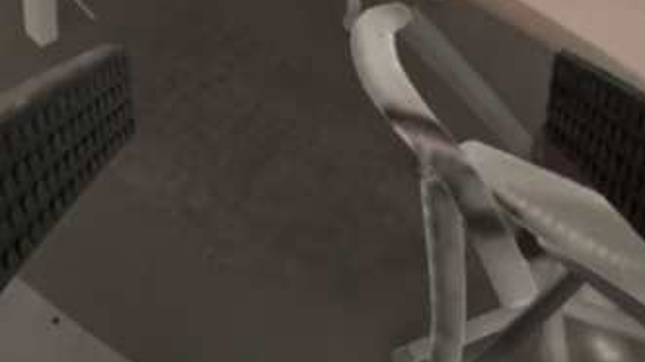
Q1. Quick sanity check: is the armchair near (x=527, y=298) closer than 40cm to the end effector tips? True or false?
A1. true

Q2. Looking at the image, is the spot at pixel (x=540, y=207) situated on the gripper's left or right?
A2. right

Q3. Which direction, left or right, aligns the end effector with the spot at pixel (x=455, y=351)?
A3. right

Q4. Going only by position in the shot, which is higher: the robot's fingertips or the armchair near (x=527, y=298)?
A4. the robot's fingertips

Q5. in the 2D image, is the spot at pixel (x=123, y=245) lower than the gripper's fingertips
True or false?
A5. true

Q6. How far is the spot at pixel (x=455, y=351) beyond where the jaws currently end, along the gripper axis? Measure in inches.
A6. 9.9

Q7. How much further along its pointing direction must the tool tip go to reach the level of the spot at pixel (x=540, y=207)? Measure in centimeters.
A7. 26.9

